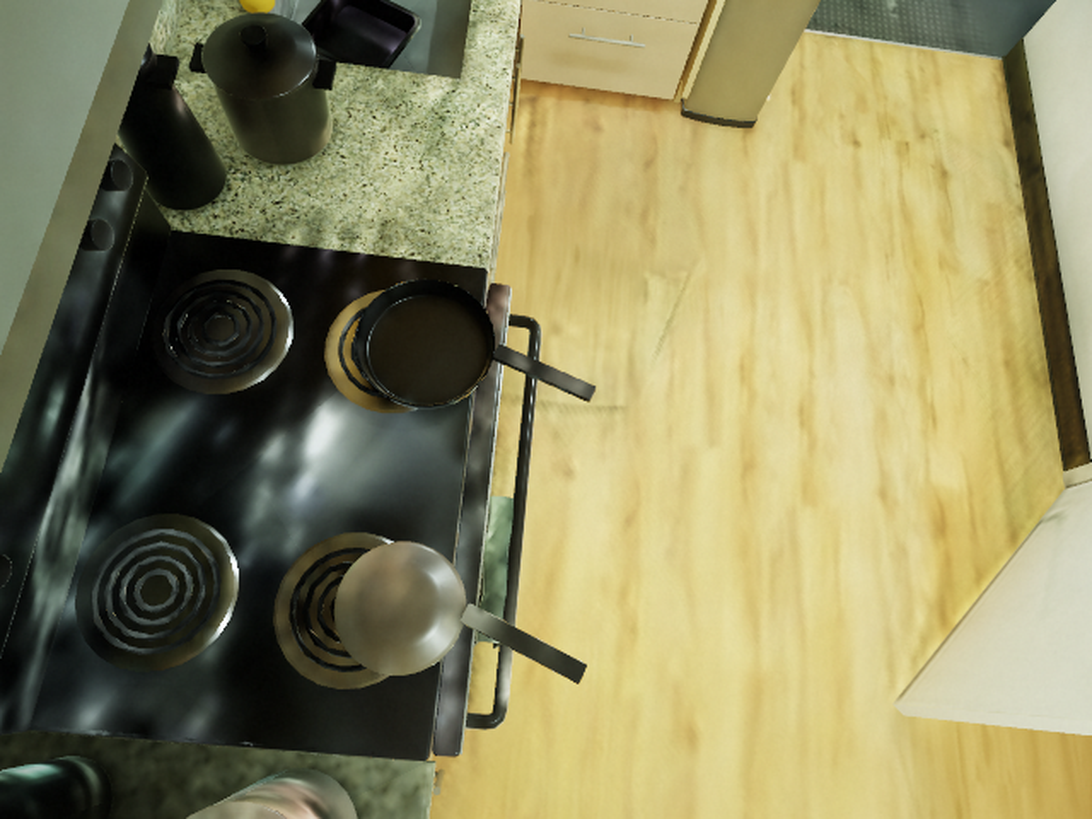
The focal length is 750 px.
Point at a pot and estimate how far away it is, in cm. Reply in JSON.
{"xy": [238, 63], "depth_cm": 112.9}
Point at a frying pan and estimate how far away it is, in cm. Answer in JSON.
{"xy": [408, 360], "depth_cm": 114.2}
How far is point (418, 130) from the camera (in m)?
1.339
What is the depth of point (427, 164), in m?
1.317
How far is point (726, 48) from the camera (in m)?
2.178
